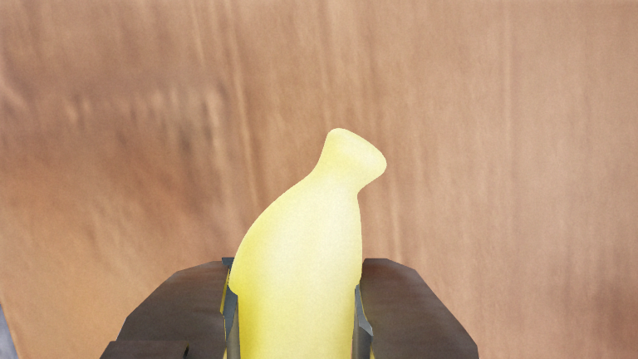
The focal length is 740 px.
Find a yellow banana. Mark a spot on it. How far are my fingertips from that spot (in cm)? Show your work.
Where the fingertips would meet: pixel (298, 312), depth ≈ 14.8 cm
Yellow banana: pixel (321, 272), depth ≈ 12.5 cm
Forward = object depth − fingertip depth = 12.5 − 14.8 = -2.3 cm
Right of the fingertips ≈ 0.5 cm
Down from the fingertips ≈ -1.1 cm
Total distance = √(forward² + right² + down²) = √((-2.3)² + 0.5² + (-1.1)²) = 2.6 cm
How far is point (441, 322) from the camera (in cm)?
11.5
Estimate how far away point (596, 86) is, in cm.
16.8
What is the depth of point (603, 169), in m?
0.175
